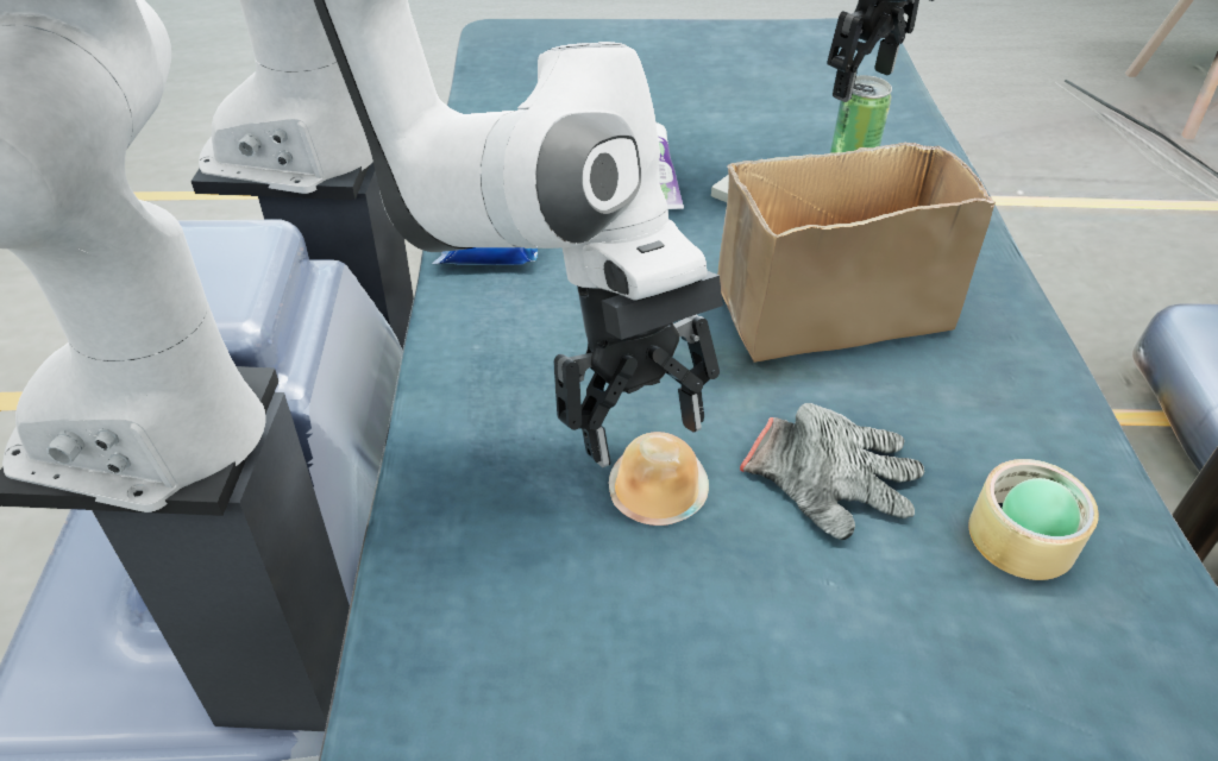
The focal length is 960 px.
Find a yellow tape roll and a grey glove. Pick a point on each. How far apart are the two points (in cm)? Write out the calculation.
Yellow tape roll: pixel (1010, 547), depth ≈ 78.8 cm
Grey glove: pixel (805, 448), depth ≈ 86.2 cm
Difference across the image ≈ 17.2 cm
Depth difference = 86.2 − 78.8 = 7.4 cm
Distance = √(difference across the image² + depth difference²) = √(17.2² + 7.4²) = 18.7 cm
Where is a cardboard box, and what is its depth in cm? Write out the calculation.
Position in the image: (853, 227)
Opposite edges: (718, 265), (985, 234)
Apparent size = √((985 − 718)² + (265 − 234)²) = 269 px
Physical size ≈ 26.9 cm
Distance from the camera = focal length × physical size / apparent size = 960 × 26.9 / 269 = 96.0 cm
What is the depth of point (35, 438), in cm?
82.7
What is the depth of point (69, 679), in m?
1.196
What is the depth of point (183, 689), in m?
1.189
